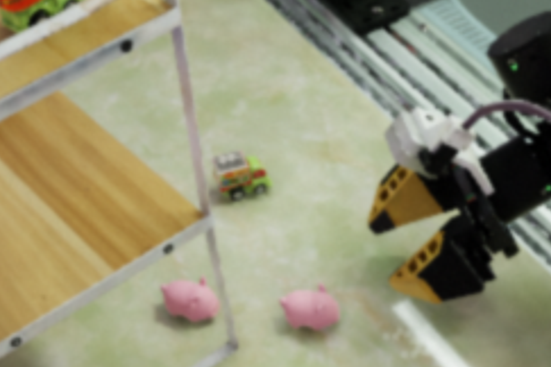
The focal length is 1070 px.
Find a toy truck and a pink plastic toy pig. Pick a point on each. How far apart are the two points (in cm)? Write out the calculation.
Toy truck: pixel (227, 175), depth ≈ 98.0 cm
Pink plastic toy pig: pixel (325, 309), depth ≈ 88.0 cm
Offset across the image ≈ 14.8 cm
Depth offset = 98.0 - 88.0 = 10.0 cm
Total distance = √(offset across the image² + depth offset²) = √(14.8² + 10.0²) = 17.9 cm
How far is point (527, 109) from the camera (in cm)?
69.6
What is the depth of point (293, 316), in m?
0.884
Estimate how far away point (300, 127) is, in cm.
106.4
